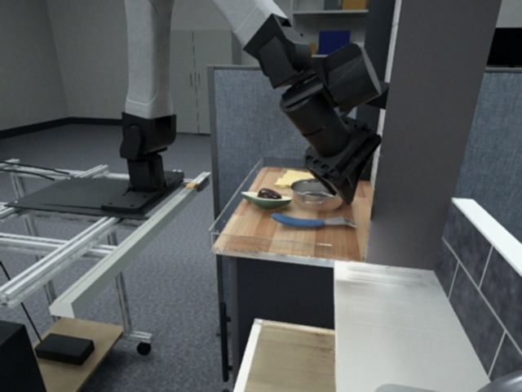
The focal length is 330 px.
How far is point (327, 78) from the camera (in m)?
0.40
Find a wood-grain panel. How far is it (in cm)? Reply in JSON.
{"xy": [249, 347], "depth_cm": 44.0}
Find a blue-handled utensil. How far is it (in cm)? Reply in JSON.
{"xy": [342, 220], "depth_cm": 50.8}
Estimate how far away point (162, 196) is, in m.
0.60
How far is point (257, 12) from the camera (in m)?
0.40
